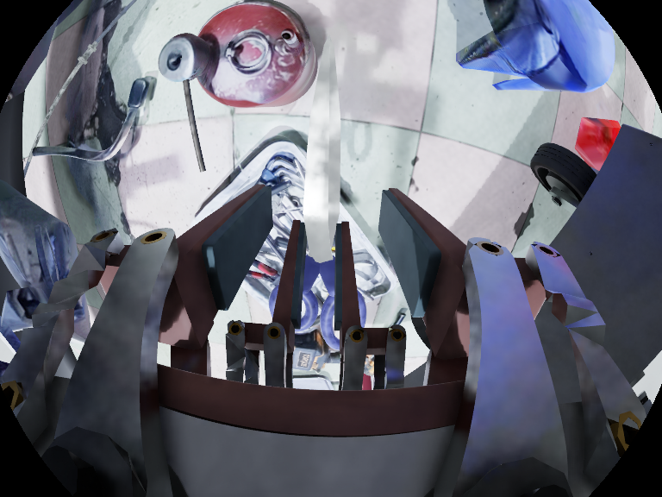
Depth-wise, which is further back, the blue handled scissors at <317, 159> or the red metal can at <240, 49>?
the red metal can
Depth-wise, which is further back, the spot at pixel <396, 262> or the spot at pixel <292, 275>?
the spot at pixel <292, 275>
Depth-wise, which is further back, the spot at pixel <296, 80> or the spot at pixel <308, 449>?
the spot at pixel <296, 80>
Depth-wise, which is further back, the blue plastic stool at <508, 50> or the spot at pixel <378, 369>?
the blue plastic stool at <508, 50>
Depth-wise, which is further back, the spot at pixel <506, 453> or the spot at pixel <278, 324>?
the spot at pixel <278, 324>
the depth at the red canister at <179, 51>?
12.5 cm
